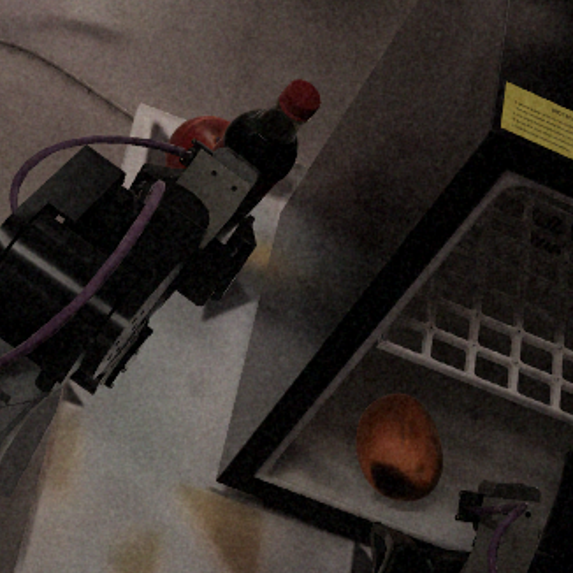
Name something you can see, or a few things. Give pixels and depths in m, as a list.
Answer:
- oval produce (401, 440): 1.187 m

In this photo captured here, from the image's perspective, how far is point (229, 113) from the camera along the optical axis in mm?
2589

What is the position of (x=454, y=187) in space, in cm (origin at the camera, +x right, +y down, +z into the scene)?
(10.4, -6.1, 90.0)

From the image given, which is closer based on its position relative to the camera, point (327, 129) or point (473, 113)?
point (473, 113)

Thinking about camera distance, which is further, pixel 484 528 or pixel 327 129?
pixel 327 129

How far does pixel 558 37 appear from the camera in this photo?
0.933 metres

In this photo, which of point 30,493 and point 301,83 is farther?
point 30,493

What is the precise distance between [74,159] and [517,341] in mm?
389

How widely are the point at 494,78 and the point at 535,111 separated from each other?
3.3 cm

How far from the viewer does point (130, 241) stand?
789 mm

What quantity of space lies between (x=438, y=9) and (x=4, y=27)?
1.529m

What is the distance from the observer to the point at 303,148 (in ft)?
8.571

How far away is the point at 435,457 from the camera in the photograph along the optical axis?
3.922ft

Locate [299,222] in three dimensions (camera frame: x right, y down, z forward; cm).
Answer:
(1.2, -5.7, 130.1)

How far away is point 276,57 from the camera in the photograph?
8.915ft

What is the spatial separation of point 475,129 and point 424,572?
35.1cm

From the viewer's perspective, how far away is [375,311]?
1006 millimetres

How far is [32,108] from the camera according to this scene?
7.938 ft
